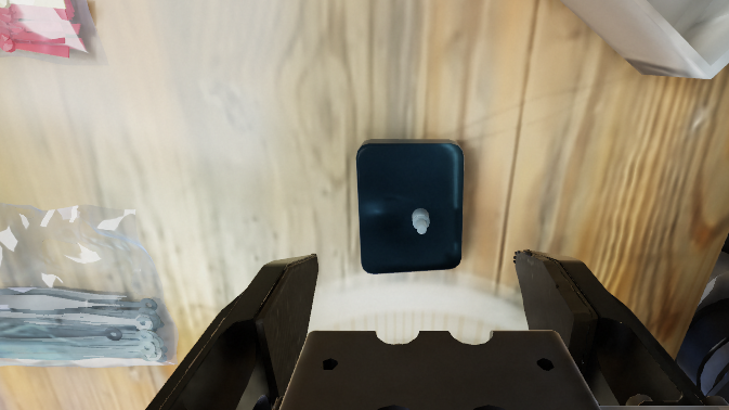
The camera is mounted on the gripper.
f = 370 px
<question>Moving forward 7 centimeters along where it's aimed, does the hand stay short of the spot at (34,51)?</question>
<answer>No</answer>
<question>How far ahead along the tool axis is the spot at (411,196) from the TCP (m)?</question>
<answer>0.034 meters</answer>
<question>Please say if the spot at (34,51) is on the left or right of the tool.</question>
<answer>Left</answer>
